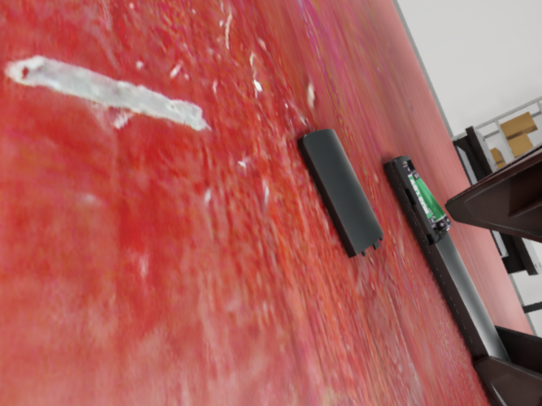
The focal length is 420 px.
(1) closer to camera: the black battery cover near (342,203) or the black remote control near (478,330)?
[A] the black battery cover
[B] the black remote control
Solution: [A] the black battery cover
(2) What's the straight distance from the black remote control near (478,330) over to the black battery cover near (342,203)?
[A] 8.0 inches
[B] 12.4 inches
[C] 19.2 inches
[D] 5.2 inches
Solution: [D] 5.2 inches
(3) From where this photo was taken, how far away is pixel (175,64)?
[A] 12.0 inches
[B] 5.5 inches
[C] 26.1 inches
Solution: [B] 5.5 inches
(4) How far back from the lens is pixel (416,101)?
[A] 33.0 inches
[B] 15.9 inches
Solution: [B] 15.9 inches
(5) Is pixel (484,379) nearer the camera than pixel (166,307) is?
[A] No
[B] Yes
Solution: [A] No
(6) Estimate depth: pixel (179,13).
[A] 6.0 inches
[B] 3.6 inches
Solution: [A] 6.0 inches
